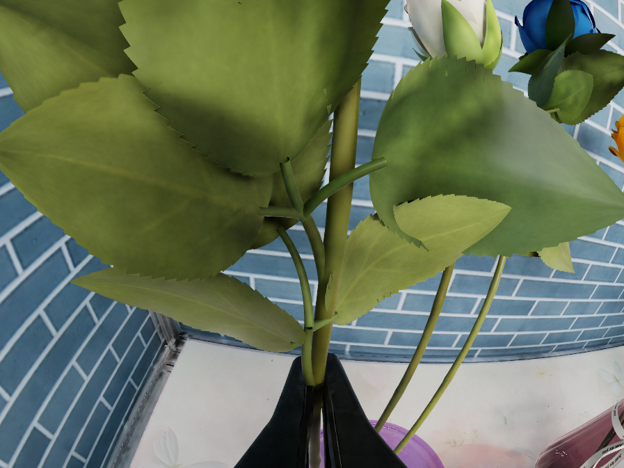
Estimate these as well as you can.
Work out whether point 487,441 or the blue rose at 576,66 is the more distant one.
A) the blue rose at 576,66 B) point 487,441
B)
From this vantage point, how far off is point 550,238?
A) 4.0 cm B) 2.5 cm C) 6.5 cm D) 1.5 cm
C)
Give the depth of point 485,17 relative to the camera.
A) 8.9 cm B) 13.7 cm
A)
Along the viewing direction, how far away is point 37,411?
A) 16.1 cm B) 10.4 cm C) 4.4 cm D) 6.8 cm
A)
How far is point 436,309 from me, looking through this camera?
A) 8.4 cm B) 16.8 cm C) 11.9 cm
C)
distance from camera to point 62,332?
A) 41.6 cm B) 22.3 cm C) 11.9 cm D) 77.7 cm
B)
